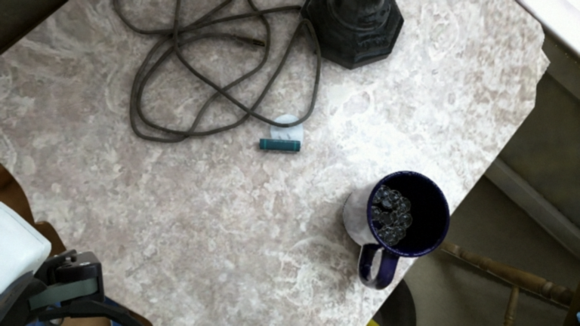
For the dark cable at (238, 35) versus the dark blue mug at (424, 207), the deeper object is the dark cable.
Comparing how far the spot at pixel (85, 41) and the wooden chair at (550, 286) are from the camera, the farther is the wooden chair at (550, 286).
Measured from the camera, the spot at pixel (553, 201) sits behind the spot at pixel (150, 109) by 20.3 in.
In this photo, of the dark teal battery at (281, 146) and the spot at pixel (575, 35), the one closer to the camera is the dark teal battery at (281, 146).
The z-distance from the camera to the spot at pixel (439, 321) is 38.0 in.
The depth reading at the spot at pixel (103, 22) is 17.1 in.
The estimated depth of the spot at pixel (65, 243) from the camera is 15.2 in.
